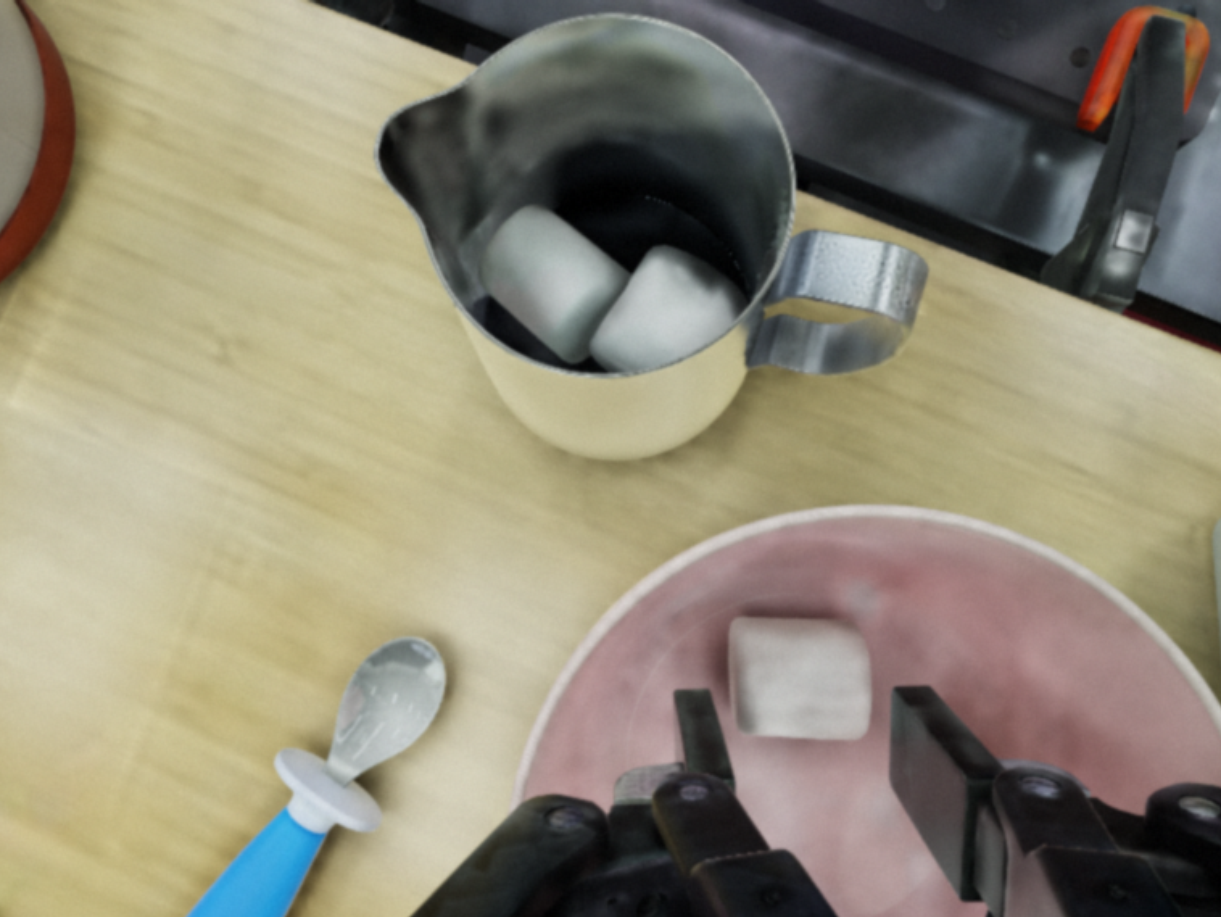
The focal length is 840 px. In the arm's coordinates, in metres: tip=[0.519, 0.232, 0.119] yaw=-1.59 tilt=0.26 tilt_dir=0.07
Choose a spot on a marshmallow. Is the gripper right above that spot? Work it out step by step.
Marshmallow: pixel (798, 687)
Going straight down, the gripper lands at: (780, 707)
Error right in the image: about 0.004 m
Error up in the image: about 0.005 m
Image right, in the arm's axes = (cos(yaw), sin(yaw)) = (cos(-1.59), sin(-1.59)) = (-0.019, -1.000)
Image up, in the arm's axes = (-sin(yaw), cos(yaw)) = (1.000, -0.019)
Move = error right * image right + error up * image up = 0.004 * (-0.019, -1.000) + 0.005 * (1.000, -0.019) = (0.005, -0.004) m
Target = tip + move = (0.519, 0.232) + (0.005, -0.004) = (0.524, 0.228) m
Distance to move = sqrt(0.005^2 + (-0.004)^2) = 0.006 m
Lined up (within 0.02 m)? 0.006 < 0.02, so yes
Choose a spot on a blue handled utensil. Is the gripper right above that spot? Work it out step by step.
Blue handled utensil: pixel (414, 693)
Going straight down, the gripper lands at: (780, 707)
Error right in the image: about -0.096 m
Error up in the image: about 0.000 m
Image right, in the arm's axes = (cos(yaw), sin(yaw)) = (cos(-1.59), sin(-1.59)) = (-0.019, -1.000)
Image up, in the arm's axes = (-sin(yaw), cos(yaw)) = (1.000, -0.019)
Move = error right * image right + error up * image up = -0.096 * (-0.019, -1.000) + 0.000 * (1.000, -0.019) = (0.002, 0.096) m
Target = tip + move = (0.519, 0.232) + (0.002, 0.096) = (0.521, 0.328) m
Distance to move = sqrt(0.002^2 + 0.096^2) = 0.096 m
Lined up (within 0.02 m)? 0.096 >= 0.02, so no
